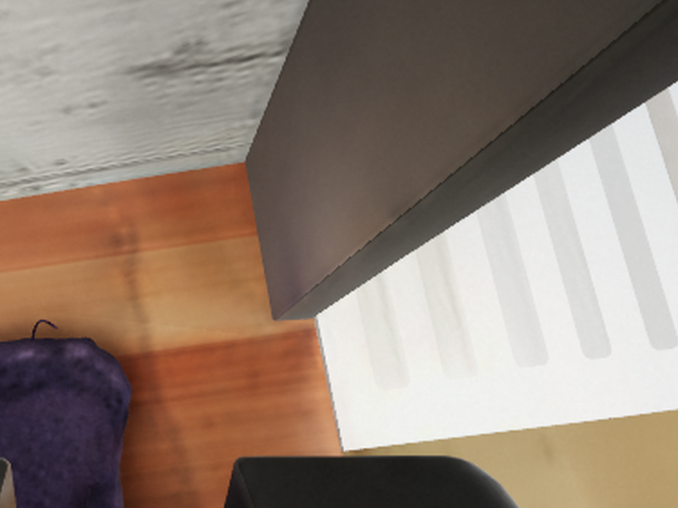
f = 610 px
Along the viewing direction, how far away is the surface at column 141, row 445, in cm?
approximately 15.5 cm
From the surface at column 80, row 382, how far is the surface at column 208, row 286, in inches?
approximately 1.8 in
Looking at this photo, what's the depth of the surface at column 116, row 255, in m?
approximately 0.163 m
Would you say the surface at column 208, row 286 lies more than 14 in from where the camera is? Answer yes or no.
no
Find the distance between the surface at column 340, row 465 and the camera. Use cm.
approximately 4.8 cm
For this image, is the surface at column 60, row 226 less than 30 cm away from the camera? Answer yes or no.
yes
